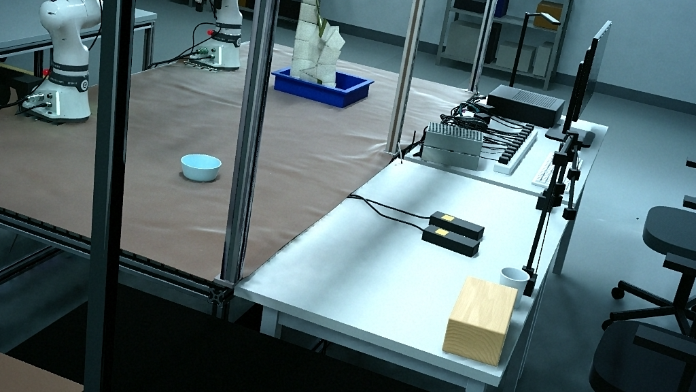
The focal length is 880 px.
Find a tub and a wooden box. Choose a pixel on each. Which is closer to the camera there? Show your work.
Tub: pixel (342, 97), depth ≈ 354.5 cm
Wooden box: pixel (485, 312), depth ≈ 194.9 cm
Depths: 194.9 < 354.5
Answer: wooden box
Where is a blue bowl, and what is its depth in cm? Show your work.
Position in the image: (196, 169)
Opposite edges: (182, 168), (219, 168)
Size in the image = 219 - 182 = 37 px
Actual size ≈ 11.0 cm
Distance from the camera = focal length * actual size / size in the image = 880 * 11.0 / 37 = 261.6 cm
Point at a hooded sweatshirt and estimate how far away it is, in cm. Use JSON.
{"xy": [312, 55], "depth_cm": 362.8}
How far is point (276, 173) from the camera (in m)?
2.76
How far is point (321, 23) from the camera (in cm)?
352.0
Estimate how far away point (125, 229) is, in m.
2.23
